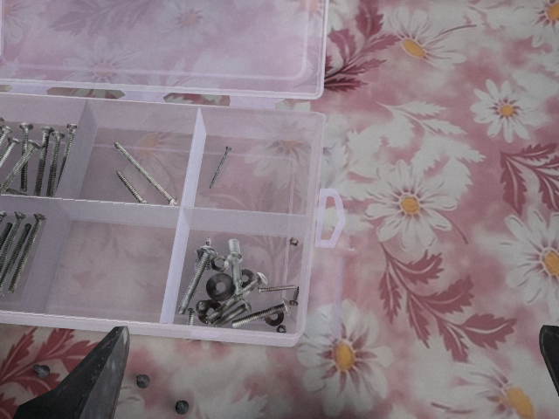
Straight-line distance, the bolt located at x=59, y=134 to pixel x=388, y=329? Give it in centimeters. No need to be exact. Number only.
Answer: 26
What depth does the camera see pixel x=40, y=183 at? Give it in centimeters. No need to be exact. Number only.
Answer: 43
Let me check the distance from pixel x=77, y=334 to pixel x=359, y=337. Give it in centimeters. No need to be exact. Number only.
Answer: 17
